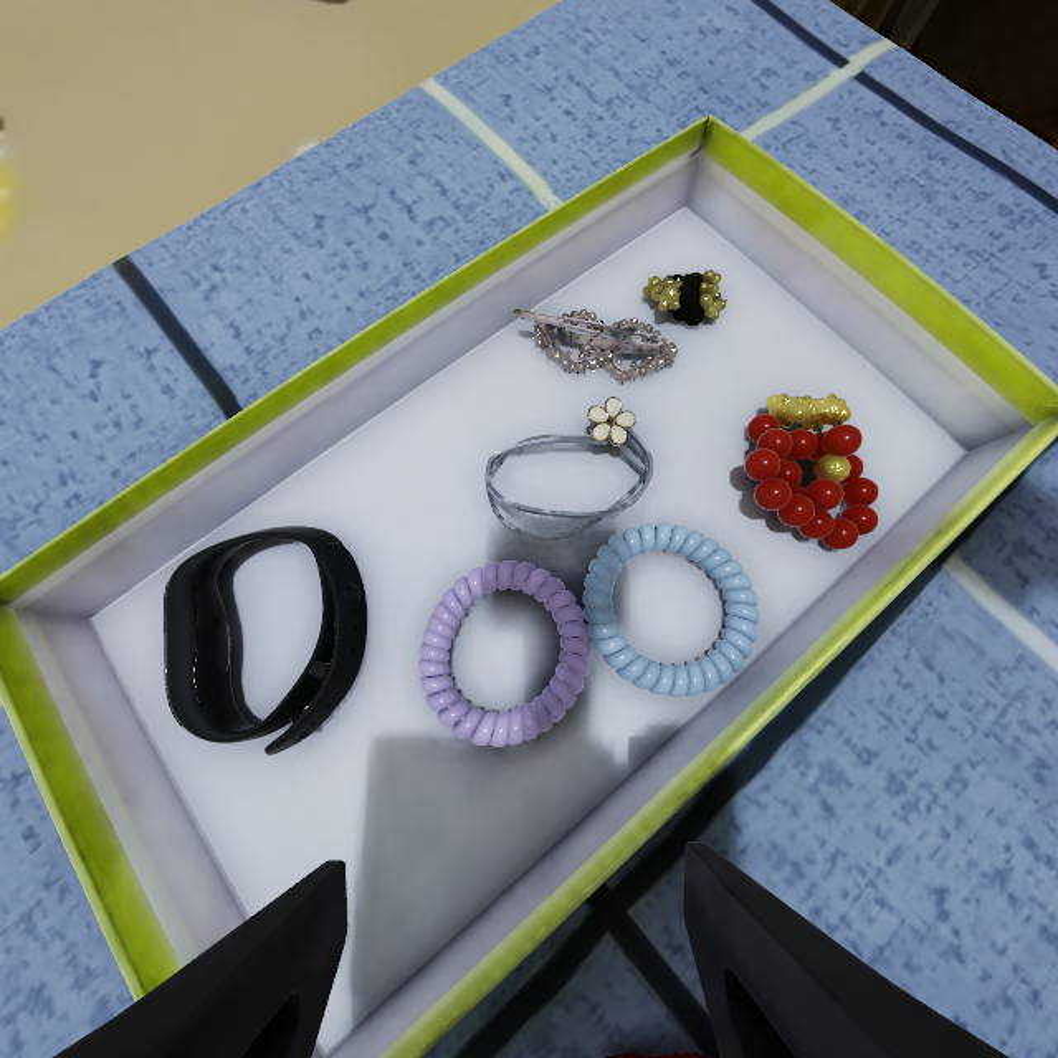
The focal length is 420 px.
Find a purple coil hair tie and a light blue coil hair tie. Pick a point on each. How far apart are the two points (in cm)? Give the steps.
Purple coil hair tie: at (476, 726), depth ≈ 13.0 cm
Light blue coil hair tie: at (685, 676), depth ≈ 12.6 cm
Difference in the image plane ≈ 6.5 cm
Depth difference = 13.0 − 12.6 = 0.4 cm
Straight-line distance = √(difference in the image plane² + depth difference²) = √(6.5² + 0.4²) = 6.5 cm
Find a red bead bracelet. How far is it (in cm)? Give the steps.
Position in the image: (840, 467)
Edges: (785, 393), (832, 548)
Span in the image = √((832 − 785)² + (548 − 393)²) = 162 px
Actual span ≈ 5.4 cm
Depth = focal length × actual span / span in the image = 420 × 5.4 / 162 = 14.0 cm
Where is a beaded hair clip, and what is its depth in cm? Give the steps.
Position in the image: (619, 341)
Edges: (534, 335), (673, 358)
Span in the image = √((673 − 534)² + (358 − 335)²) = 141 px
Actual span ≈ 5.3 cm
Depth = focal length × actual span / span in the image = 420 × 5.3 / 141 = 15.8 cm
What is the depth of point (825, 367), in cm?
16.3
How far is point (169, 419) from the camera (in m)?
0.162
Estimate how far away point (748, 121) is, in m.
0.195
